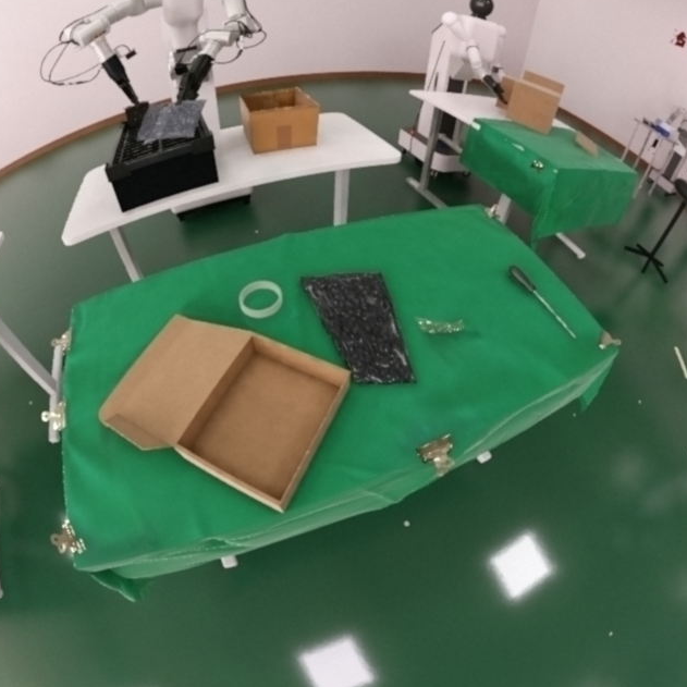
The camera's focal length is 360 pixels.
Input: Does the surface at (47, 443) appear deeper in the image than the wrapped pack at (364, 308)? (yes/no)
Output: yes
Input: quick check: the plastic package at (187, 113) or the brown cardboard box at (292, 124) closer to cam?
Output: plastic package
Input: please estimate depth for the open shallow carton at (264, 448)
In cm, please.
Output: 53.1
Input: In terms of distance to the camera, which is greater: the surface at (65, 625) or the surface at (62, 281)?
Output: surface at (62, 281)
